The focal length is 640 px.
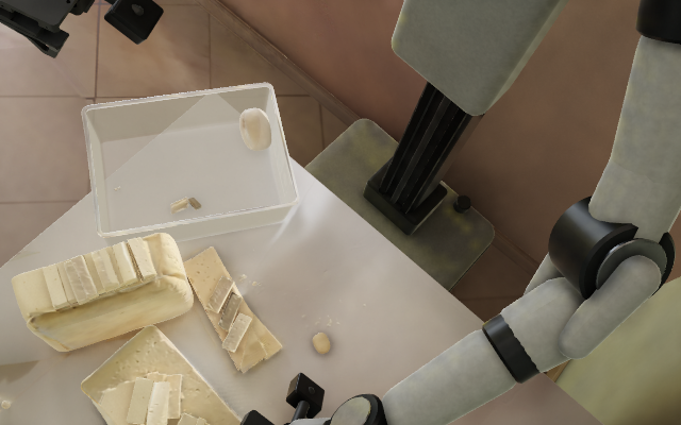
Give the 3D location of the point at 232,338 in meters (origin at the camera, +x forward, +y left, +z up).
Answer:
(0.854, 0.144, -0.168)

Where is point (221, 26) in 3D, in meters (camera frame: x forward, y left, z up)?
(1.973, 0.365, 0.574)

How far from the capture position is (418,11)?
802mm

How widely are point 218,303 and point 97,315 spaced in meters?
0.170

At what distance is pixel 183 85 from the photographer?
6.161 feet

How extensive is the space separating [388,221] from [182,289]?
0.854m

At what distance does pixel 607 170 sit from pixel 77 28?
1.766 m

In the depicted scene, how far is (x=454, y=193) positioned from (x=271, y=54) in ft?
2.299

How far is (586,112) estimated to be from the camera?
1.250 metres

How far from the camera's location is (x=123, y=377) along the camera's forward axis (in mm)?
759

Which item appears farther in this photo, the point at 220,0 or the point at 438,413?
the point at 220,0

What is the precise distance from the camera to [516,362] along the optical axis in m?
0.570

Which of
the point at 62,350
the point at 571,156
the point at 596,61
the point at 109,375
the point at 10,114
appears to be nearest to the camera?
the point at 109,375

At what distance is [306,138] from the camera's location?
186.6 centimetres

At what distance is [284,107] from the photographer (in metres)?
1.895

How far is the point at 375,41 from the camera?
1.547 meters

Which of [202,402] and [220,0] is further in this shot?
[220,0]
